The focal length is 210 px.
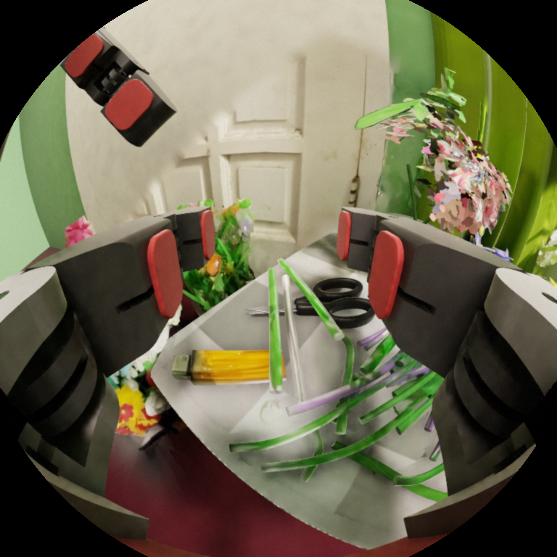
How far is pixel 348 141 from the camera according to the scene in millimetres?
314

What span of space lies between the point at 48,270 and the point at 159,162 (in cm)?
54.6

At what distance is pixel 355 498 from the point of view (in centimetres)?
6.7

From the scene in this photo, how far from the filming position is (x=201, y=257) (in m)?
0.134

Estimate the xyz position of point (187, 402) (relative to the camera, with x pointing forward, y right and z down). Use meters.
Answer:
(0.119, -0.062, 0.085)

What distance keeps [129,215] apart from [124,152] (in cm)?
21.0

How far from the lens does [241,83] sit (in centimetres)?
27.9

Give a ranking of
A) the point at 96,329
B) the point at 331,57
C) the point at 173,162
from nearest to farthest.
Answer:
the point at 96,329 < the point at 331,57 < the point at 173,162

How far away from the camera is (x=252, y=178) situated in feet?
1.329

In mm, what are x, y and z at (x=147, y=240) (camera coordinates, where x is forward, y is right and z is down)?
(63, -45, -13)

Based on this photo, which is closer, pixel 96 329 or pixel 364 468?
pixel 96 329

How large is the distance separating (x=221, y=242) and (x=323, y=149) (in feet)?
0.835

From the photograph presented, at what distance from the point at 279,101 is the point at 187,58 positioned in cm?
25.1

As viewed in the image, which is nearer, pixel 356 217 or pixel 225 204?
pixel 356 217

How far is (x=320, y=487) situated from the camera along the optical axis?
0.077 metres

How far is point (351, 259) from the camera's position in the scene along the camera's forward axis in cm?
13.5

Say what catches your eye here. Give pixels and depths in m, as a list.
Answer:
- long green straw [369,460]: 0.084 m
- orange lighter [241,365]: 0.134 m
- potted flowers [483,205]: 0.089 m
- purple straw [345,391]: 0.113 m
- thin translucent rod [299,371]: 0.132 m

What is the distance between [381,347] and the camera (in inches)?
5.61
